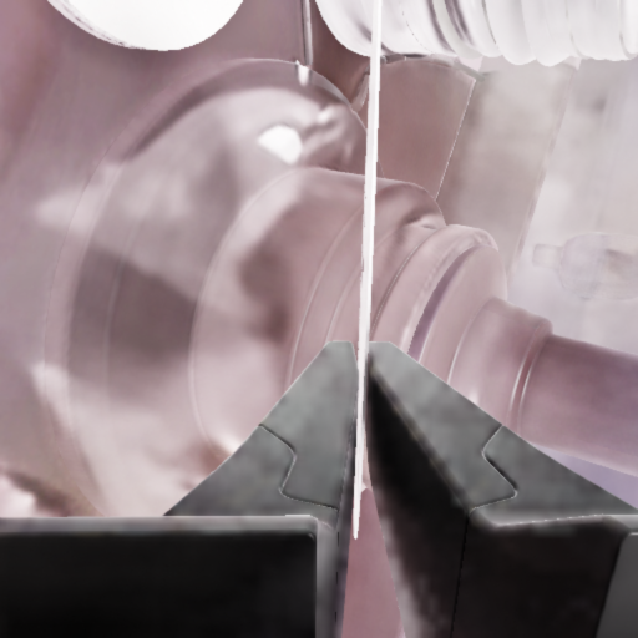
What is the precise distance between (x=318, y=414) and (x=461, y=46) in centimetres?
32.8

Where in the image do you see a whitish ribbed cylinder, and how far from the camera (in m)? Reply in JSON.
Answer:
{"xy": [423, 25], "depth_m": 0.343}

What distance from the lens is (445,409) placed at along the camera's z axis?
0.271ft

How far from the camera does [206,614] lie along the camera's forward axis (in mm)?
40

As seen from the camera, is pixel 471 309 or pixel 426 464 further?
pixel 471 309

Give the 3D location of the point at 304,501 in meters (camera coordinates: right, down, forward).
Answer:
(-0.001, 0.017, 0.062)

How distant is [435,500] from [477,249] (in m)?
0.233

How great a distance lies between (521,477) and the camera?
6.7 centimetres

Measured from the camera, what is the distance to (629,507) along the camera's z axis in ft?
0.201

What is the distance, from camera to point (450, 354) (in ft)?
0.911

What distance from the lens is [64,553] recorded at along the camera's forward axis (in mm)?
37

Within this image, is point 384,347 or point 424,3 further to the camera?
point 424,3

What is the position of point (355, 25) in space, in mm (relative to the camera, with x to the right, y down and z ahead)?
(20, -158, 366)

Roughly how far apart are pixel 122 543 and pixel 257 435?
38mm

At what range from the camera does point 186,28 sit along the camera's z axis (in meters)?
0.274

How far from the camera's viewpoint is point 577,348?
0.278 m

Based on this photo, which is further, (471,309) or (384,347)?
(471,309)
